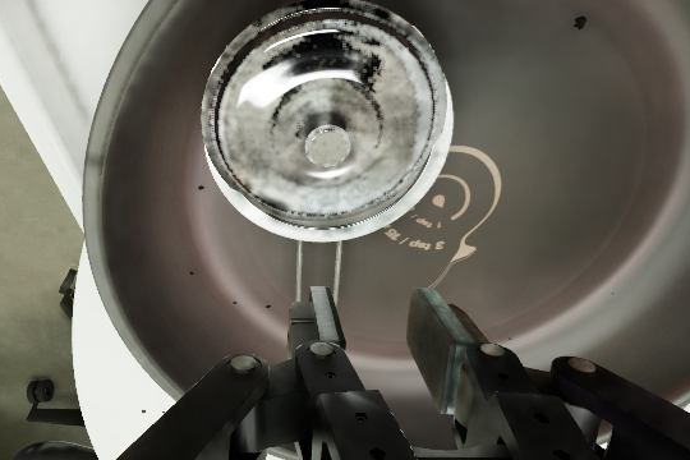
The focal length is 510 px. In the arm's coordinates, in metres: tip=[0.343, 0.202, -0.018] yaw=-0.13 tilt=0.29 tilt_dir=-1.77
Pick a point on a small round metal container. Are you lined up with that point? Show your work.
Small round metal container: pixel (353, 225)
Going straight down, the gripper lands at: (347, 210)
Gap right in the picture ≈ 0.004 m
Gap up in the picture ≈ -0.011 m
Picture right, in the arm's axes = (cos(yaw), sin(yaw)) = (cos(-0.13), sin(-0.13)) = (0.992, -0.130)
Picture up, in the arm's axes = (-sin(yaw), cos(yaw)) = (0.130, 0.992)
Move = gap right · picture right + gap up · picture up = 0.004 · (0.992, -0.130) + (-0.011) · (0.130, 0.992) = (0.003, -0.011) m
Target = tip + move = (0.343, 0.202) + (0.003, -0.011) = (0.346, 0.191) m
Distance to move = √(0.003² + (-0.011)²) = 0.011 m
Lined up (within 0.02 m)? 0.011 < 0.02, so yes
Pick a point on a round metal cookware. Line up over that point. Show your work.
Round metal cookware: pixel (357, 141)
Going straight down, the gripper lands at: (347, 210)
Gap right in the picture ≈ 0.000 m
Gap up in the picture ≈ 0.034 m
Picture right, in the arm's axes = (cos(yaw), sin(yaw)) = (cos(-0.13), sin(-0.13)) = (0.992, -0.130)
Picture up, in the arm's axes = (-sin(yaw), cos(yaw)) = (0.130, 0.992)
Move = gap right · picture right + gap up · picture up = 0.000 · (0.992, -0.130) + 0.034 · (0.130, 0.992) = (0.004, 0.034) m
Target = tip + move = (0.343, 0.202) + (0.004, 0.034) = (0.347, 0.236) m
Distance to move = √(0.004² + 0.034²) = 0.034 m
Lined up before the move (within 0.02 m)? 0.034 ≥ 0.02, so no
